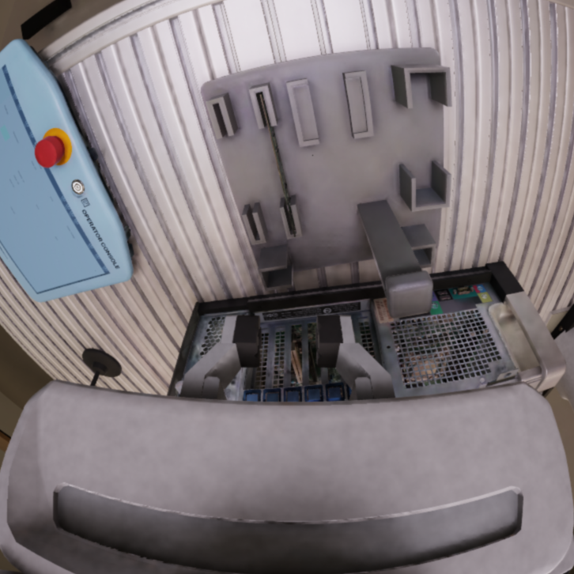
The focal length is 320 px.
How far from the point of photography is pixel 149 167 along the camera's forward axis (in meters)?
0.280

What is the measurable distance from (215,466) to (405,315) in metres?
0.166

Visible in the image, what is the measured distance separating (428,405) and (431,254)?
23.6 centimetres

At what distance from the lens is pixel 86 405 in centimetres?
8.8

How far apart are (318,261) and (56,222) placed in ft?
0.986

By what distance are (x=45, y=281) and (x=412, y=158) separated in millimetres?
461

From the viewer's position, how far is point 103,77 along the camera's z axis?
0.220 meters

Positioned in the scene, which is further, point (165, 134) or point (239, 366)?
point (165, 134)

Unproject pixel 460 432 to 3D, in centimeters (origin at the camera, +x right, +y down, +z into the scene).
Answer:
(5.4, 4.6, 8.1)

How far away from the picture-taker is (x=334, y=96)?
23.0cm

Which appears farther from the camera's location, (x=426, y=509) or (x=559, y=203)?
(x=559, y=203)

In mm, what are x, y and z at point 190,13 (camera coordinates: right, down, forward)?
(-81, -226, 184)

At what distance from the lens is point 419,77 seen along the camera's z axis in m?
0.211

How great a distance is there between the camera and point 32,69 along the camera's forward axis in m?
0.167

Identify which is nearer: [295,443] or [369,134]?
[295,443]

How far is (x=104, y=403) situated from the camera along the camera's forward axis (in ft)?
0.294

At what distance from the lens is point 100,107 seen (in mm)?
233
